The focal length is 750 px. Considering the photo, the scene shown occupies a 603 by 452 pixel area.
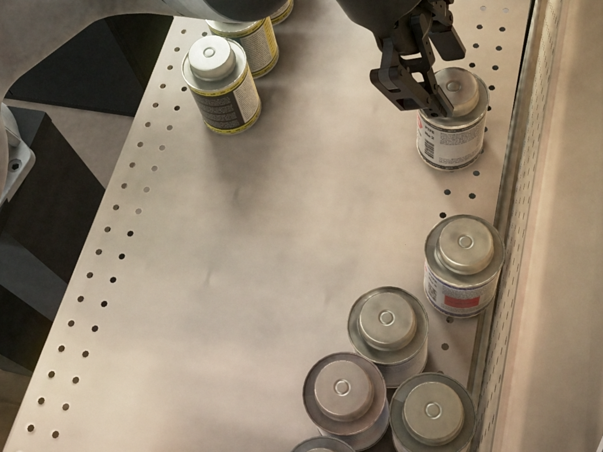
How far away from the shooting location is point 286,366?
0.683 meters

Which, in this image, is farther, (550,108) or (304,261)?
(304,261)

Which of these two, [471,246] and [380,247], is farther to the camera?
[380,247]

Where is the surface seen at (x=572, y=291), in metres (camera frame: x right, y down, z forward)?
(0.159, 0.039, 0.441)

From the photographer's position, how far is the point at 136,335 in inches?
28.17

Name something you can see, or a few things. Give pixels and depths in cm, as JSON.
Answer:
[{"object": "can", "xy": [211, 86], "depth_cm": 73.2}]

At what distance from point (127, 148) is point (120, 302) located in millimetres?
177

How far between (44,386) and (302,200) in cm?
30.3

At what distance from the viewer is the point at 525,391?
423mm

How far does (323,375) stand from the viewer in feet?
1.887

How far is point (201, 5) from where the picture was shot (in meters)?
0.437

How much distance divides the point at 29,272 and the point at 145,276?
0.946 ft

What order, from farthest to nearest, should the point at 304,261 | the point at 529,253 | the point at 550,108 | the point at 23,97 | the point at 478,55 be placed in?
the point at 23,97, the point at 478,55, the point at 304,261, the point at 550,108, the point at 529,253

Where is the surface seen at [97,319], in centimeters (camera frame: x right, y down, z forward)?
(-19.8, 9.1, 72.8)

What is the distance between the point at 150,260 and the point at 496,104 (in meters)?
0.384

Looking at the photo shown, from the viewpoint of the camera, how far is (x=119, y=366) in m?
0.705

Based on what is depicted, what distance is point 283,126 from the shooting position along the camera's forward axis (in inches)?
31.25

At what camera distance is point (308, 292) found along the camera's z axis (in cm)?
71.0
